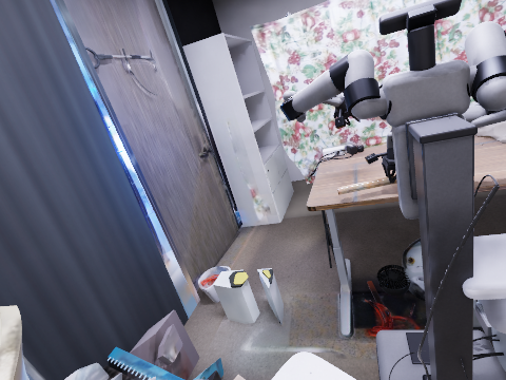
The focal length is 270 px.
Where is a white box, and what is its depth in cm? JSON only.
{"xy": [247, 307], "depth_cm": 176.8}
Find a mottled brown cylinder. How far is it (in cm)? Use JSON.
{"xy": [378, 183], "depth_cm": 113.0}
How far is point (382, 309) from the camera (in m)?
1.64
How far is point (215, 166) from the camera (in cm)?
270.0
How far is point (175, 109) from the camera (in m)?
2.31
